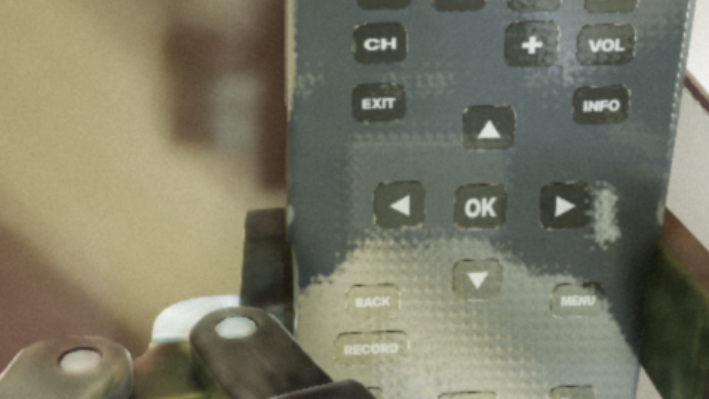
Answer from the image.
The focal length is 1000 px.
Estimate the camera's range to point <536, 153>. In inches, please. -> 5.7 inches
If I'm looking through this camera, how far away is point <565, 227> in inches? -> 5.9 inches
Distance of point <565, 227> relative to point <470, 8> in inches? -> 1.4 inches
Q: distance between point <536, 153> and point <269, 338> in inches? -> 2.0 inches
